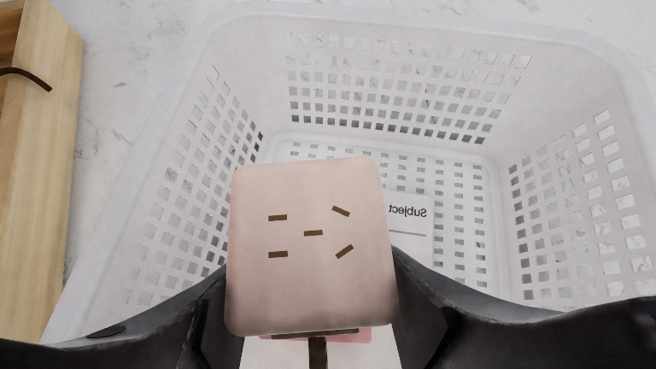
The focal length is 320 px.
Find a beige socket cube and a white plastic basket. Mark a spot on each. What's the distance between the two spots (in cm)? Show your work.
Beige socket cube: at (280, 272), depth ~ 10.3 cm
White plastic basket: at (559, 97), depth ~ 20.9 cm
Gap across the image ~ 18.9 cm
Depth gap = 20.9 - 10.3 = 10.6 cm
Straight-line distance = sqrt(gap across the image**2 + depth gap**2) = sqrt(18.9**2 + 10.6**2) = 21.7 cm
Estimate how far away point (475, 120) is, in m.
0.24
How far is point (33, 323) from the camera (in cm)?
20.7
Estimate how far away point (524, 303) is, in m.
0.21
